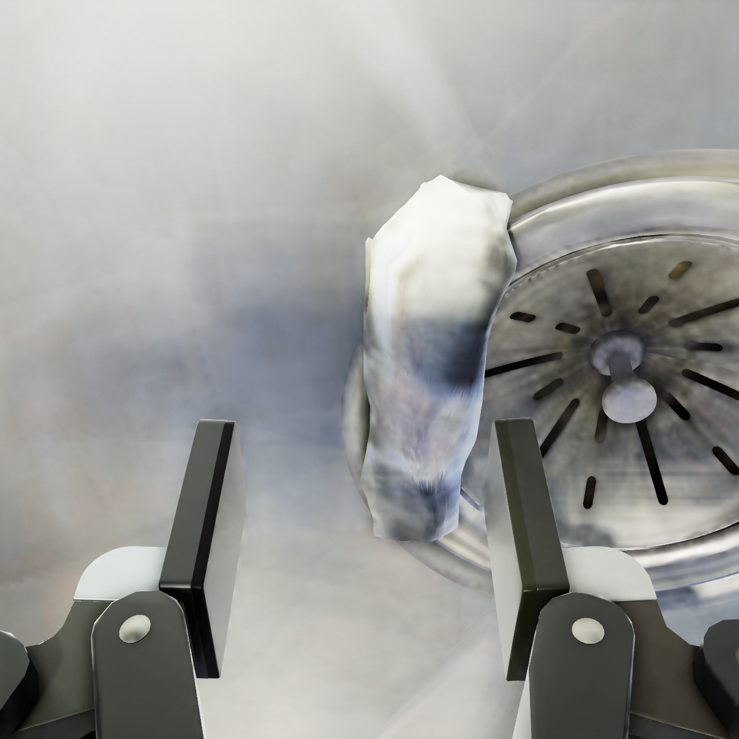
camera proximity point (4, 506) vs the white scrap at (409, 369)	The white scrap at (409, 369)
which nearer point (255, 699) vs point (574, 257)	Point (574, 257)
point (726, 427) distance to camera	19.9 cm
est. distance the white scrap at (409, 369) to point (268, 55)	6.2 cm
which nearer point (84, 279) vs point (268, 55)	Point (268, 55)
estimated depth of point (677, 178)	14.7 cm
